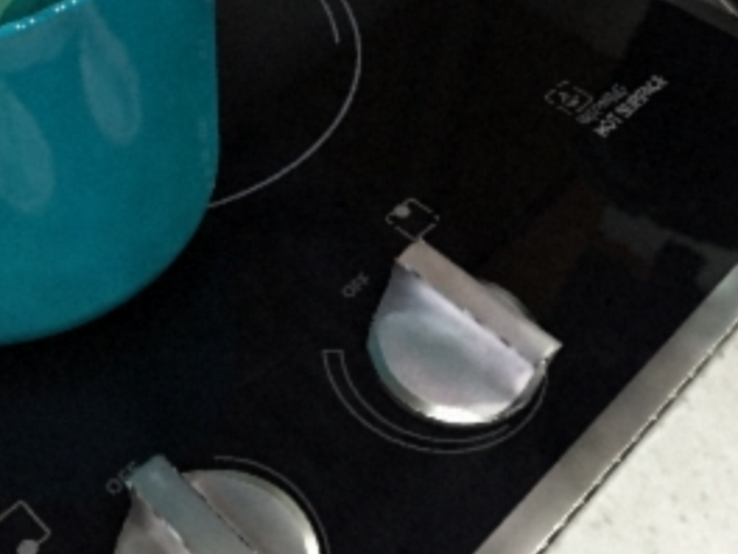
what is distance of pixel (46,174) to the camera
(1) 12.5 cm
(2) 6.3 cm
(1) 12.5 cm
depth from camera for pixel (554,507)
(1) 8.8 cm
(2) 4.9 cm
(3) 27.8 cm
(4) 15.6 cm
(4) 15.6 cm
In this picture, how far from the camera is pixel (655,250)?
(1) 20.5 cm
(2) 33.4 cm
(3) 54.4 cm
(1) 20.5 cm
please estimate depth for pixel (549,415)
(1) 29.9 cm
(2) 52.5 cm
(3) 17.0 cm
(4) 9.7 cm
(3) 17.0 cm
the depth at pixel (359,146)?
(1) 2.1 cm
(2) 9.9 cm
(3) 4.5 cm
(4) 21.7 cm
(4) 21.7 cm
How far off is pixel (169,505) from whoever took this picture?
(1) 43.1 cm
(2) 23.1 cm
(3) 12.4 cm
(3) 12.4 cm
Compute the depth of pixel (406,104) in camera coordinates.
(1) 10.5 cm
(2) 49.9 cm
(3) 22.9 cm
(3) 22.9 cm
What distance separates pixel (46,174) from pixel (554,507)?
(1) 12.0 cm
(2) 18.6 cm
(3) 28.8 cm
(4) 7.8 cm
(1) 12.0 cm
